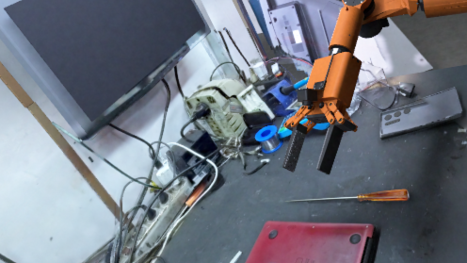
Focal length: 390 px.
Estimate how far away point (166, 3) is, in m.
1.003
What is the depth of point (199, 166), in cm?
98.4
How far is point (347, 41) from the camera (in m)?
0.654
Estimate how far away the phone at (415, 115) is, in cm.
81.3
